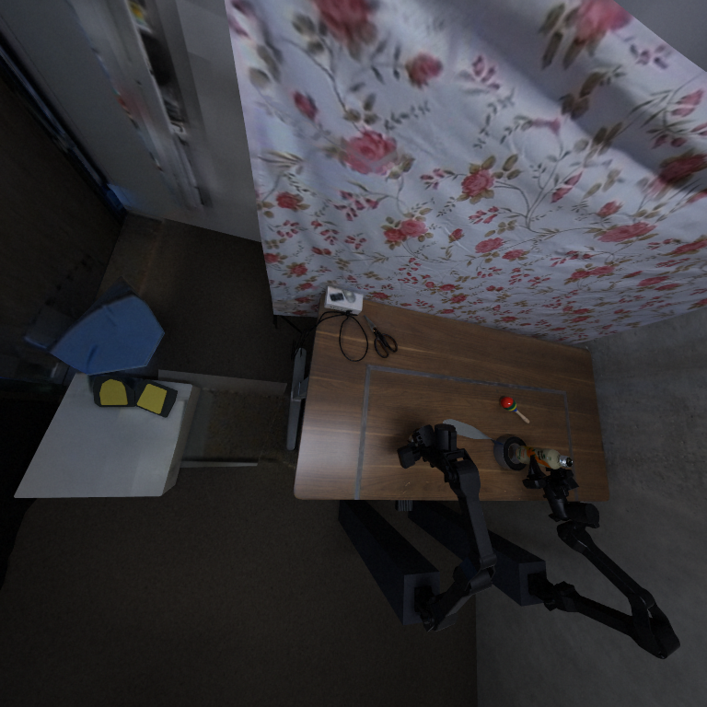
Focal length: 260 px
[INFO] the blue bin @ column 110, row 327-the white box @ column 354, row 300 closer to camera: white box
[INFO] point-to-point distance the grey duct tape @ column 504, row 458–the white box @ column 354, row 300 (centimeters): 86.2
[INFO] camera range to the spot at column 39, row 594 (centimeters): 120.2
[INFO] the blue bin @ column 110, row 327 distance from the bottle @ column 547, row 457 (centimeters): 183.8
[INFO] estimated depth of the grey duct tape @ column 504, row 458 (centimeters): 103.3
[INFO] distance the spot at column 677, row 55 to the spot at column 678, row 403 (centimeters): 135.2
